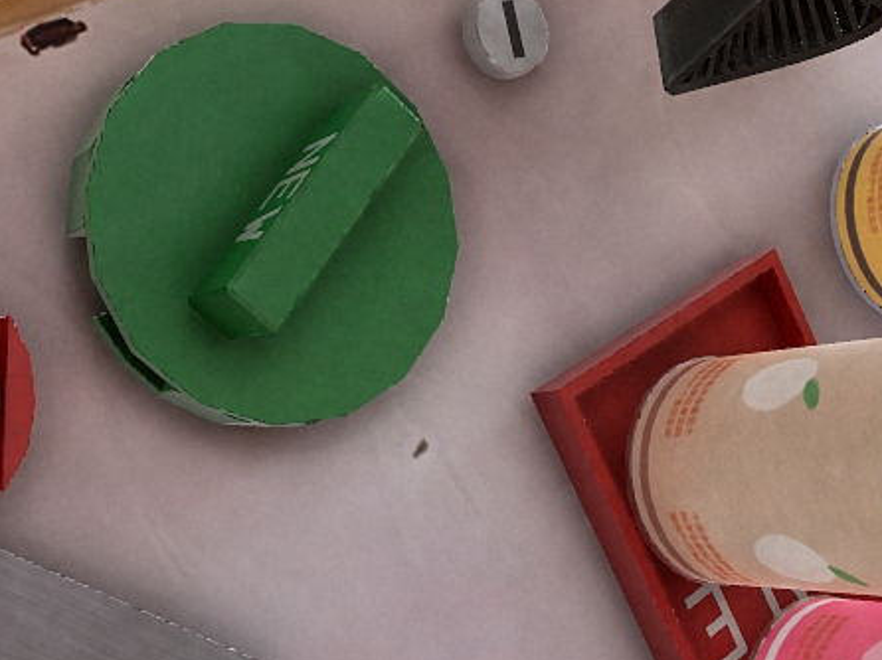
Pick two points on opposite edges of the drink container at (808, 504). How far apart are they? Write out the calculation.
True span ~ 5.8 cm
Edge pixels: (808, 346), (808, 590)
Span in pixels = 590 - 346 = 244 px
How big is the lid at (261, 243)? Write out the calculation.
True span ~ 9.0 cm
Edge pixels: (256, 424), (268, 23)
Span in pixels = sqrt((268 - 256)**2 + (424 - 23)**2) = 401 px
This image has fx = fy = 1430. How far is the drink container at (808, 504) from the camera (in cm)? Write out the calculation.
Distance = focal length * true span / span in pixels = 1430 * 5.8 / 244 = 34.0 cm
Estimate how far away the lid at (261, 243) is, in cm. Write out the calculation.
Distance = focal length * true span / span in pixels = 1430 * 9.0 / 401 = 32.1 cm
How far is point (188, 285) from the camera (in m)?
0.307
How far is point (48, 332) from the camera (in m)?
0.308
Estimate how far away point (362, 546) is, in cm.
33.8
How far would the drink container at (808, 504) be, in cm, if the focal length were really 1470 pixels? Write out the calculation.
Distance = focal length * true span / span in pixels = 1470 * 5.8 / 244 = 34.9 cm
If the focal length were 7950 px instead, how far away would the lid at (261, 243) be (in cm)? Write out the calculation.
Distance = focal length * true span / span in pixels = 7950 * 9.0 / 401 = 178.4 cm
